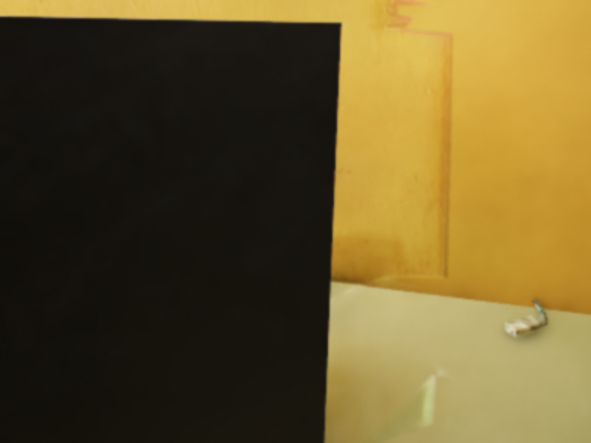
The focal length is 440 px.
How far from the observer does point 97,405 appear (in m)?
0.31

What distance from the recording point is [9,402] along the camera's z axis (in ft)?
0.96

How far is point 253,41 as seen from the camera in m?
0.23

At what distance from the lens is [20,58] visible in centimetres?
21.6

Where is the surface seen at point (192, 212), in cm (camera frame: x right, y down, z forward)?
(-5.4, -0.9, 26.5)

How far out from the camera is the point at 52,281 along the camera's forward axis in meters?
0.27

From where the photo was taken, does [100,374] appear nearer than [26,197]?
No

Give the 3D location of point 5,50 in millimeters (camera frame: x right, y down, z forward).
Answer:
(-127, -80, 214)

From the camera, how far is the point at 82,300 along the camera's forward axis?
275 millimetres

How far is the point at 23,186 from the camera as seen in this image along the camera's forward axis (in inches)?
9.54

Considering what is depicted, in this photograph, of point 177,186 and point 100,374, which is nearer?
point 177,186

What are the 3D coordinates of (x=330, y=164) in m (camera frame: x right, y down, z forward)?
(0.023, -0.037, 0.268)

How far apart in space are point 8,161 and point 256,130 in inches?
4.53

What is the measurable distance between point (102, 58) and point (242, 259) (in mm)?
133

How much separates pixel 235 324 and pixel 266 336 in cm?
2.4

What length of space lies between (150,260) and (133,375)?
7.5 cm

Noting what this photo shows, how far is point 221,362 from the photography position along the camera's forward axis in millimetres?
313

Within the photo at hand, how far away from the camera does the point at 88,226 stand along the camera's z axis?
10.13 inches

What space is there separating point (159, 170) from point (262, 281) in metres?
0.09

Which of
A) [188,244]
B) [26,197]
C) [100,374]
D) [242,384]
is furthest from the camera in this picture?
[242,384]

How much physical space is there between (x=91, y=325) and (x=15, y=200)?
0.08 meters

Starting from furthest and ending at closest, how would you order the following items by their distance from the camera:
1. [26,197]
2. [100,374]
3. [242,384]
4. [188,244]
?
[242,384] > [100,374] > [188,244] > [26,197]
